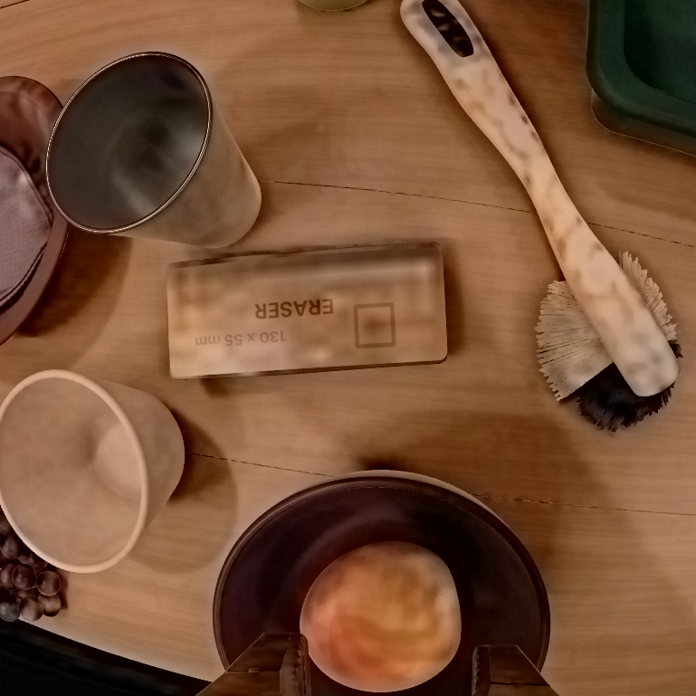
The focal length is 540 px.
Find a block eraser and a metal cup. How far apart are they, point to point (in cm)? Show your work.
Block eraser: at (387, 284), depth ~ 23.5 cm
Metal cup: at (147, 170), depth ~ 22.5 cm
Difference in the image plane ~ 12.9 cm
Depth difference = 23.5 - 22.5 = 1.0 cm
Straight-line distance = sqrt(difference in the image plane**2 + depth difference**2) = sqrt(12.9**2 + 1.0**2) = 12.9 cm
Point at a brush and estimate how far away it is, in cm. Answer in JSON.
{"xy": [624, 378], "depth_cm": 23.3}
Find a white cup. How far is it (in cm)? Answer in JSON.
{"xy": [71, 467], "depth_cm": 25.8}
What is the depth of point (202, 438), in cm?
27.4
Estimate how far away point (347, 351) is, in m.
0.238
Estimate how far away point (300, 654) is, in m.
0.139
